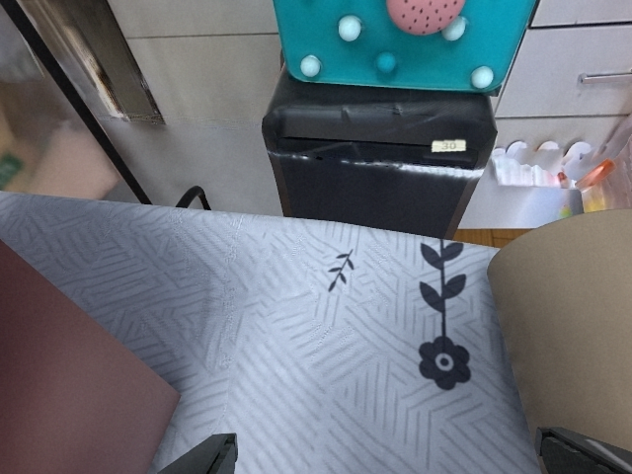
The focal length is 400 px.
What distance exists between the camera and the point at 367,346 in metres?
0.21

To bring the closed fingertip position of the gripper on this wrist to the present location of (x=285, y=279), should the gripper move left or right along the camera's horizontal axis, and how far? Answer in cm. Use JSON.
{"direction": "left", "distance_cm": 3.2}

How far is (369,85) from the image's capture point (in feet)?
1.88

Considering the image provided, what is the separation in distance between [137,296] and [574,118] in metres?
0.90

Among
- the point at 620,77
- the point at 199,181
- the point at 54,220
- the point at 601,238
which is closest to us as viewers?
the point at 601,238

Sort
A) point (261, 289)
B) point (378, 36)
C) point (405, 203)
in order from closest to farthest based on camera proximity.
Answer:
point (261, 289) < point (378, 36) < point (405, 203)

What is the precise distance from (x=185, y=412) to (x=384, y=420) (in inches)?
3.73

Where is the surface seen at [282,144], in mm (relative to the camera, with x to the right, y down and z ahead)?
(-47, -132, 574)

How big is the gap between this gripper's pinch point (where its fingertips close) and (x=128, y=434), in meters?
0.12

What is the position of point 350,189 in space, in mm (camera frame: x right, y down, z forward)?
(54, -76, 639)

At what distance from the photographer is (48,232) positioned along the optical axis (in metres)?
0.26

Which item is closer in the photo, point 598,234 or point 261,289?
point 598,234

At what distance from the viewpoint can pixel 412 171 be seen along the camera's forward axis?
1.940ft

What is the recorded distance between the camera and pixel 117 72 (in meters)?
0.83

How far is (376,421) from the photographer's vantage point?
18.7 cm

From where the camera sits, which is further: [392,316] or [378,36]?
[378,36]

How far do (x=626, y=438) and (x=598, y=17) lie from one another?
2.507ft

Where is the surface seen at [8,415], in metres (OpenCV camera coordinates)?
(-0.074, 0.043, 0.096)

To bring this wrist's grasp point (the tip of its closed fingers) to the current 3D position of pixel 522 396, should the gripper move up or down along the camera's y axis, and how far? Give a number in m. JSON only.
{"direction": "down", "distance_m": 0.022}

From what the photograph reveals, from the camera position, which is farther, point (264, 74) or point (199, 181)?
point (199, 181)

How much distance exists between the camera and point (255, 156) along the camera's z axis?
3.243 feet

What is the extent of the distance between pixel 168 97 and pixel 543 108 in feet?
2.54

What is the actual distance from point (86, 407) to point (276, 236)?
0.14 metres

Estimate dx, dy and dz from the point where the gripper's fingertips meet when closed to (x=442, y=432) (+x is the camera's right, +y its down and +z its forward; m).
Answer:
(0.043, 0.047, 0.102)

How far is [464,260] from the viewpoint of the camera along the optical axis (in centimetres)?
23.2

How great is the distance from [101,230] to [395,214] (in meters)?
0.50

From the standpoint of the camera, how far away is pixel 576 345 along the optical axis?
139 mm
